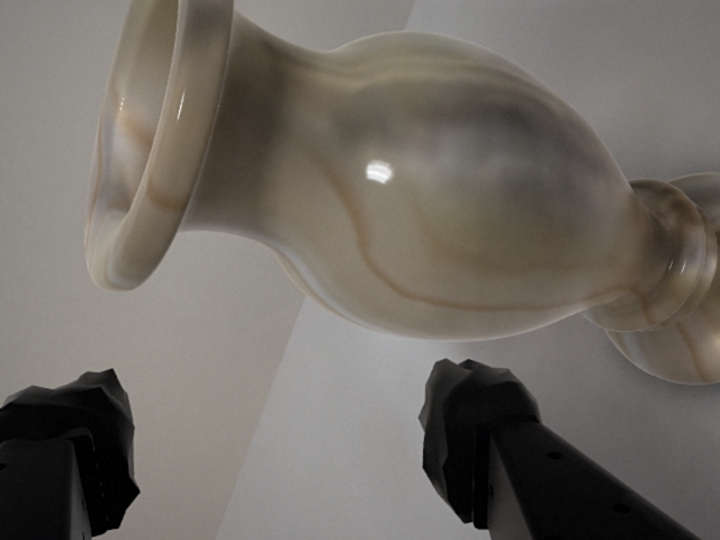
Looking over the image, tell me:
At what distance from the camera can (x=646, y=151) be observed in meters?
0.26

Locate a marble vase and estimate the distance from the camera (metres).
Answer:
(388, 162), 0.122 metres

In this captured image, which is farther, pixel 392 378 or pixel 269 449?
pixel 269 449

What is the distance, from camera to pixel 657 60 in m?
0.26

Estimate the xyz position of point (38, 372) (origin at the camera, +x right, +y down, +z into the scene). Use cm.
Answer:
(-39.6, 12.7, 78.6)

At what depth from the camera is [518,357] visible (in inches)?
11.50

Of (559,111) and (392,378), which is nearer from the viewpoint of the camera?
(559,111)

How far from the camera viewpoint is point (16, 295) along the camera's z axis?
2.384 ft

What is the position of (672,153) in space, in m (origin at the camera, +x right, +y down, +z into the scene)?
(0.120, -0.045, 0.246)

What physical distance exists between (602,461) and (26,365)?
727 millimetres

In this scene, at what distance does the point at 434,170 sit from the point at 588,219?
4.3 cm

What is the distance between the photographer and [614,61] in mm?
276

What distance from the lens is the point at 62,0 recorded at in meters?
0.61

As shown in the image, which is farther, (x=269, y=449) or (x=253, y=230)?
(x=269, y=449)

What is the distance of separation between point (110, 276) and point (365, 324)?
0.06 meters

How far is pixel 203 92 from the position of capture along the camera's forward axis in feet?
0.31

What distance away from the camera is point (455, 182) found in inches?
4.82

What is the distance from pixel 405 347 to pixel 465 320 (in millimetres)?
224
